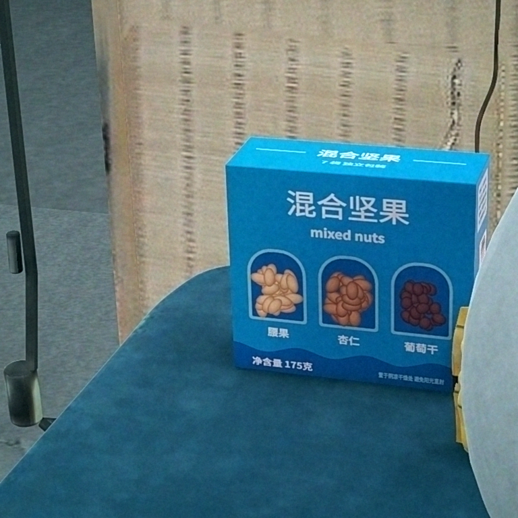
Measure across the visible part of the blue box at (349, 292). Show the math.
Real span ≈ 14.9 cm
Endpoints: (343, 379), (360, 144)
Apparent span = √((360 - 343)² + (379 - 144)²) = 236 px
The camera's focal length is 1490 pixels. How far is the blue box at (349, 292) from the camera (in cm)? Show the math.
Distance from the camera = focal length · real span / apparent span = 1490 · 14.9 / 236 = 94.1 cm
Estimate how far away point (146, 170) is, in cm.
161.4
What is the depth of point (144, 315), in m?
1.690
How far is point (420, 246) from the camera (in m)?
0.892
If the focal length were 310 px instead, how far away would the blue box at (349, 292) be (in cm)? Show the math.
Distance from the camera = focal length · real span / apparent span = 310 · 14.9 / 236 = 19.6 cm
